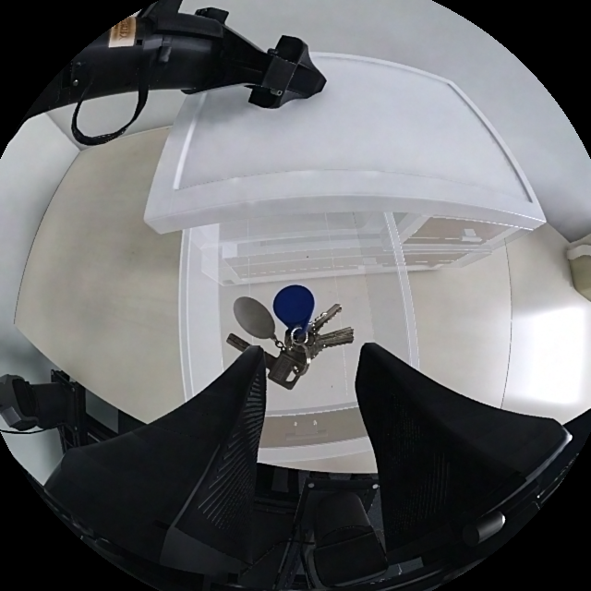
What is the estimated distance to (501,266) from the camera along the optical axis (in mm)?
352

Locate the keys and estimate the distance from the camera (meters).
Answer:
(258, 319), 0.170 meters

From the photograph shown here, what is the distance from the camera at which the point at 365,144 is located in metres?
0.121

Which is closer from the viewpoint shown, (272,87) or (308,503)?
(272,87)

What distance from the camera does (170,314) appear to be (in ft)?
1.091

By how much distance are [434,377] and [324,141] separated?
375 mm

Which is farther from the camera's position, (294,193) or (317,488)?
(317,488)

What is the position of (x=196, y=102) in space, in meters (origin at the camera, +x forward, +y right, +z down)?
(0.131, -0.088, -0.171)

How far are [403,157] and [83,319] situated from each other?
1.931ft

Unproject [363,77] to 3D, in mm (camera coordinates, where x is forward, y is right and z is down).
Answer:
(146, 70, -227)

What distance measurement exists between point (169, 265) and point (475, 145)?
1.504 feet

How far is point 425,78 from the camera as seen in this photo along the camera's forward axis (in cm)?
15.7

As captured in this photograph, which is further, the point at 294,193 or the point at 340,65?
the point at 340,65

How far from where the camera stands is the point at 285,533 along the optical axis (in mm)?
254

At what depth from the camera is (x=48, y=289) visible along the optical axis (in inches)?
13.43

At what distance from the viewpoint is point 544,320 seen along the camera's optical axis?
327 mm

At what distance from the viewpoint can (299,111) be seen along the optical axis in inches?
5.06

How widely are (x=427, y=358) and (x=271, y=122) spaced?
0.381 metres
